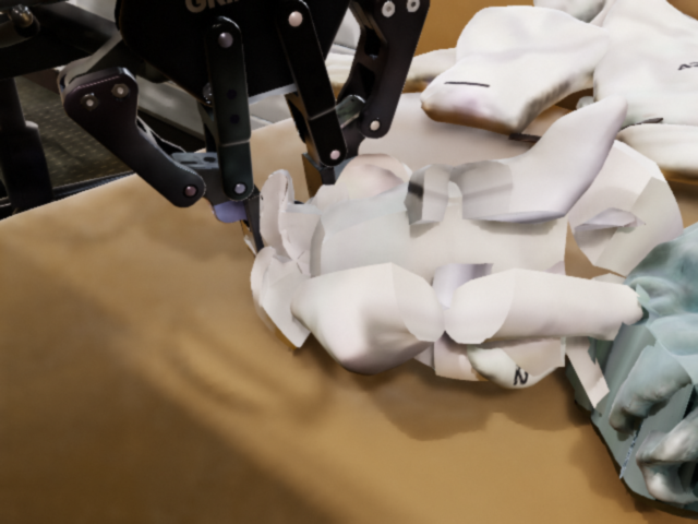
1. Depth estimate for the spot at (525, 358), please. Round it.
Looking through the camera, the spot at (525, 358) is about 0.22 metres away.
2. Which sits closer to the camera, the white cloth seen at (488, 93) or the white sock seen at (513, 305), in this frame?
Weighing the white cloth seen at (488, 93) against the white sock seen at (513, 305) for camera distance, the nearer is the white sock.
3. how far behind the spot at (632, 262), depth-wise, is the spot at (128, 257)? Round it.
The depth of the spot at (128, 257) exceeds that of the spot at (632, 262) by 0.07 metres.
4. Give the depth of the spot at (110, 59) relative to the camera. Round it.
Seen from the camera, the spot at (110, 59) lies at a depth of 0.22 metres.
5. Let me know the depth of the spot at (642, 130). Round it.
The depth at the spot at (642, 130) is 0.39 metres.
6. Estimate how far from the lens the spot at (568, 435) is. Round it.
From the viewpoint of this photo, the spot at (568, 435) is 0.24 metres away.
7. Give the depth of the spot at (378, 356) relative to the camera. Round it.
The distance from the camera to the spot at (378, 356) comes out to 0.21 metres.
